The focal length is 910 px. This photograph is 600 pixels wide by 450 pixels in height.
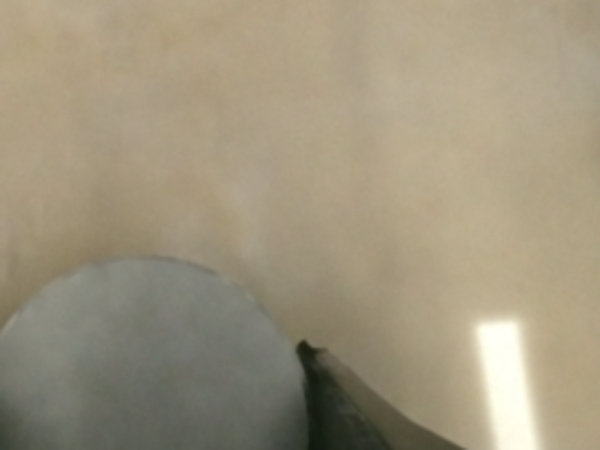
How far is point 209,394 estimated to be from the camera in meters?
0.128

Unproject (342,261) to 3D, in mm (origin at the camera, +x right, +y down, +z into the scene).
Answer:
(8, 7, 189)

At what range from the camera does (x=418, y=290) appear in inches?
7.46

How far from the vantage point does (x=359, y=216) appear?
0.627 ft

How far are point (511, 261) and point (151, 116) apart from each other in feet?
0.262

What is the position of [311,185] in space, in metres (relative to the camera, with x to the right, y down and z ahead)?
(0.002, -0.008, 0.191)

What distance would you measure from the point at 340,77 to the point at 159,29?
0.040m

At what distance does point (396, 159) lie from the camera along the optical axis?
0.638 ft

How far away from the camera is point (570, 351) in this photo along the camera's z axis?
19.1 cm

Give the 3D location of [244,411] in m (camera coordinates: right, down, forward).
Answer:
(-0.008, 0.026, 0.128)

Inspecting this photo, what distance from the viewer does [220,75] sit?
0.634 ft

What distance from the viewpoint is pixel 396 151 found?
0.195 m

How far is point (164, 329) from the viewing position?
0.129 metres

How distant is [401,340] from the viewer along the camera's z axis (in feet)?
0.614
